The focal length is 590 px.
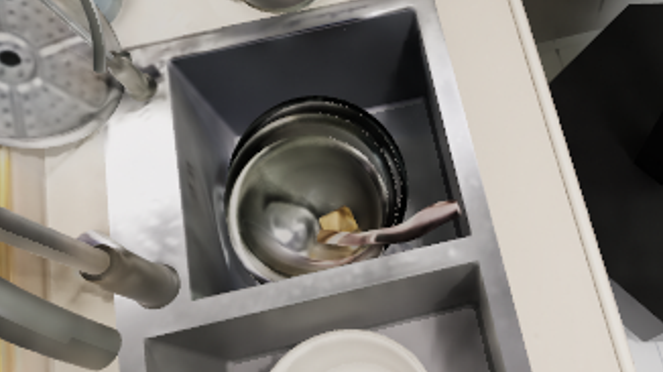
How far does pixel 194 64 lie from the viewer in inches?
31.88

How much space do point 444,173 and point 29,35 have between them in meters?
0.515

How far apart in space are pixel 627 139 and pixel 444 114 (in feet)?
2.339

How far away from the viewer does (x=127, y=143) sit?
0.768 meters

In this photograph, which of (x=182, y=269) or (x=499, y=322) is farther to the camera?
(x=182, y=269)

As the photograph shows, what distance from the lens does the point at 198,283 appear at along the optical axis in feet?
2.293

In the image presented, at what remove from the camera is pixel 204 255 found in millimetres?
737

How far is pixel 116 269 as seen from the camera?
1.943 feet

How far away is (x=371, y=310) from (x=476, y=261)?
0.172 meters

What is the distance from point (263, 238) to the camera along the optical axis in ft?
2.650

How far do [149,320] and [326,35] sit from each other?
393 mm

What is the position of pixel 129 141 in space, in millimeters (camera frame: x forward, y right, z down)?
(769, -217, -46)

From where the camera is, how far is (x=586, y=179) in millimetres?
1172

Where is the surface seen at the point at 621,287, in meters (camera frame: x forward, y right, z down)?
(1.071, 0.585, 0.202)

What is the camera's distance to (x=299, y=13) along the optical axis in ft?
2.576
